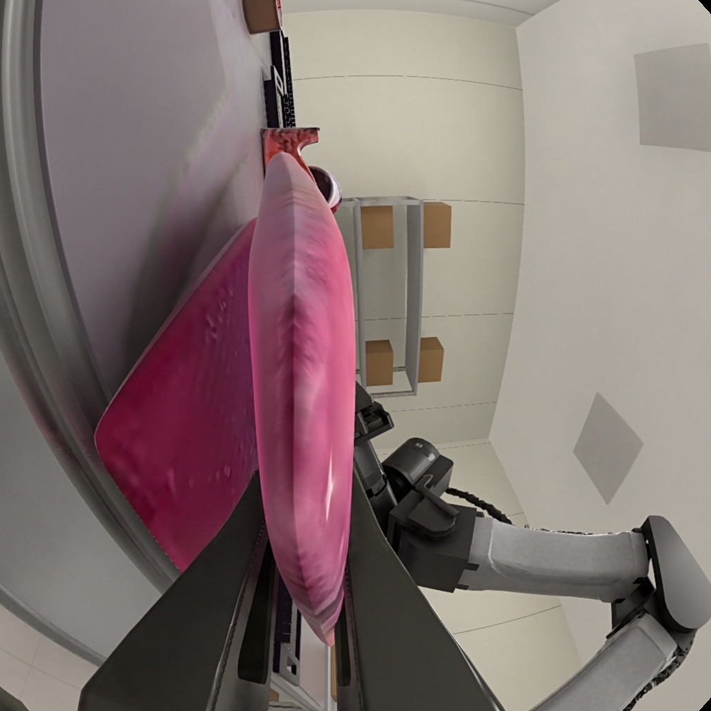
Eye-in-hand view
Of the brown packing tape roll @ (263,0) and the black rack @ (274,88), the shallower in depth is the brown packing tape roll.
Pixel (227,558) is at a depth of 5cm.
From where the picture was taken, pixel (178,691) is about 3cm away.
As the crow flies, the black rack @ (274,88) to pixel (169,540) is 68cm.
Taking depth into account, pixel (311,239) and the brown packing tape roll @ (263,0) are 55cm apart.
